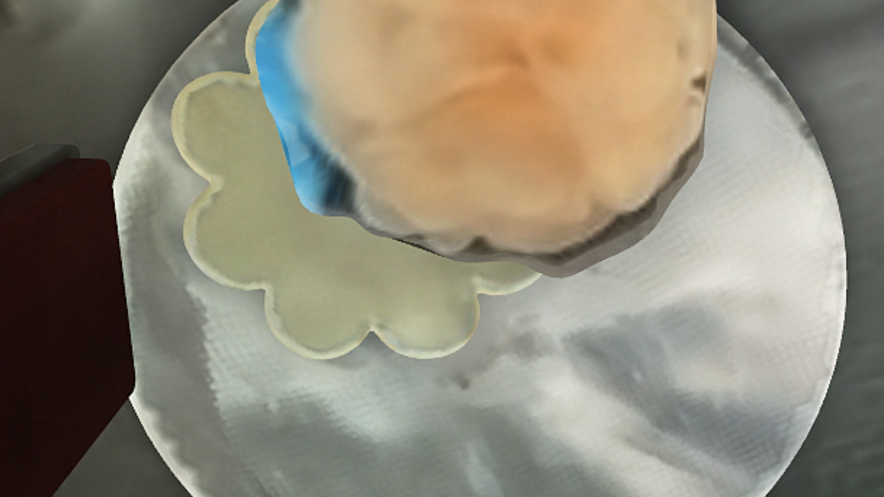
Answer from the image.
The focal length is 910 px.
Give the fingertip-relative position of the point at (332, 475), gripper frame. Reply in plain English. About 27 mm to the left, 46 mm down and 36 mm forward.
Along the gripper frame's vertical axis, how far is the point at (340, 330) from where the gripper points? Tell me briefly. Shift 24 mm down.
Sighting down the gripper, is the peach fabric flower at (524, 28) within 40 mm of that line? Yep
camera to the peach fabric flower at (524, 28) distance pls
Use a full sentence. The camera is 99 mm from the peach fabric flower at (524, 28).
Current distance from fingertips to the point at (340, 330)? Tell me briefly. The gap is 49 mm.
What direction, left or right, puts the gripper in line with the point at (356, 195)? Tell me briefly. Left, that's it.
